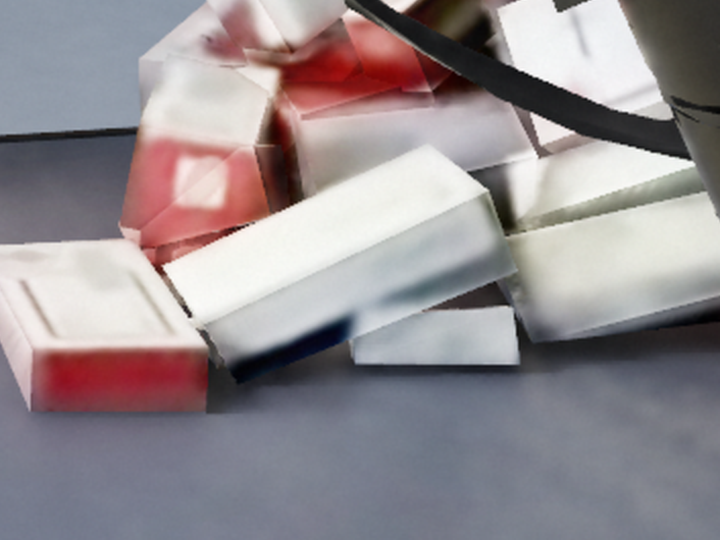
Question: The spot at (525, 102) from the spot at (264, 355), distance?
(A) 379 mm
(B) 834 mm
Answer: A

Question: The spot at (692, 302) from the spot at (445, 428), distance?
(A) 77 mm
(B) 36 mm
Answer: A

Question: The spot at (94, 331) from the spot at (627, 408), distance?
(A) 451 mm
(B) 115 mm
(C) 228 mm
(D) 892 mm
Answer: B

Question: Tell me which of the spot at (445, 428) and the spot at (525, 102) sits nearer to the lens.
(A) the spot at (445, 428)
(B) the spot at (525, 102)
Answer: B

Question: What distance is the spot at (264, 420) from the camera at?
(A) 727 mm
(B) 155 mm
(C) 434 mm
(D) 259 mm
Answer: A

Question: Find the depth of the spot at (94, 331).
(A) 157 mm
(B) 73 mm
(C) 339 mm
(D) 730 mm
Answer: D

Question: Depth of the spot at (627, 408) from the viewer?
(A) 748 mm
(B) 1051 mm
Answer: A

